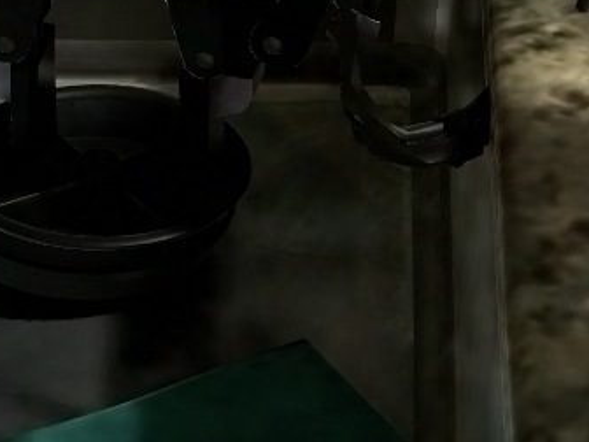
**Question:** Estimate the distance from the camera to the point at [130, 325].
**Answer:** 32.7 inches

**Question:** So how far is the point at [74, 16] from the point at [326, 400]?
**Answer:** 7.7 inches

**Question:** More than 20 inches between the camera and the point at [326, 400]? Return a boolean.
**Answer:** true

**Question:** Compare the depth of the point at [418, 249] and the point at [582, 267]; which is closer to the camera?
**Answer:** the point at [582, 267]

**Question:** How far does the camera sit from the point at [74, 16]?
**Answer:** 36.5 inches

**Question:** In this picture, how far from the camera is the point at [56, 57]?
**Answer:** 36.7 inches

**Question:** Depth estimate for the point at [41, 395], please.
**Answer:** 31.7 inches

